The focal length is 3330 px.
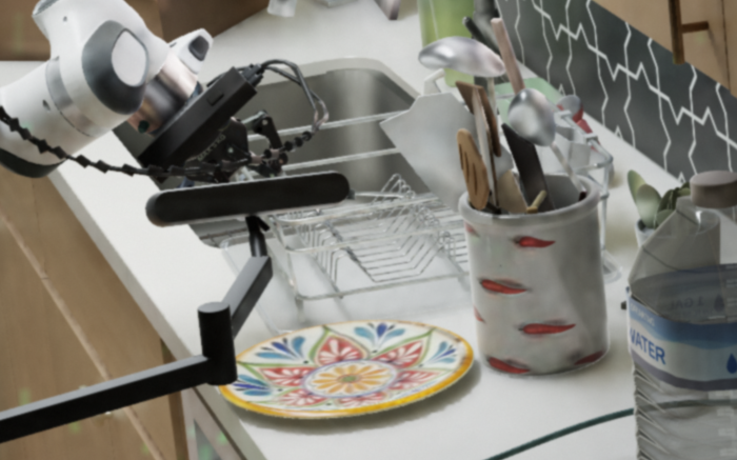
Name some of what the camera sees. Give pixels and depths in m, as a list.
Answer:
- silver wire dish rack (400, 202): 3.544 m
- large water bottle (725, 336): 2.926 m
- floral plate (342, 387): 3.390 m
- white utensil crock (541, 285): 3.334 m

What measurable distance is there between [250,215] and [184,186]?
74.4cm

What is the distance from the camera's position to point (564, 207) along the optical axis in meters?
3.319

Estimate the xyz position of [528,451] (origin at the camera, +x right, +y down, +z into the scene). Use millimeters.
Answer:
(153, 212, 3189)

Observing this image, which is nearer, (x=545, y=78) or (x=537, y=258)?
(x=537, y=258)

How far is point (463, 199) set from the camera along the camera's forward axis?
3381 mm

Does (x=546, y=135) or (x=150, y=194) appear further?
(x=150, y=194)

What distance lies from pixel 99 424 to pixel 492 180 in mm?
1031

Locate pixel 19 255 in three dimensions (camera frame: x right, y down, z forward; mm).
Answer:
(-504, 37, 4812)

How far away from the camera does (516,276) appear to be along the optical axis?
10.941ft

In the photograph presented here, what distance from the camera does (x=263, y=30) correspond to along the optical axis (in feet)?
15.652

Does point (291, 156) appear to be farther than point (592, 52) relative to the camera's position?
Yes

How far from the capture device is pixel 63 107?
3.385 meters

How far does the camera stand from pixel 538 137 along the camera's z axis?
3.327m

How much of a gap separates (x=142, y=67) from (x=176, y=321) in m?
0.352

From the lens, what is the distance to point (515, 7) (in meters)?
4.439

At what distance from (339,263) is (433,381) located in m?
0.440

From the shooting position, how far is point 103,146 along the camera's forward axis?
14.124 feet
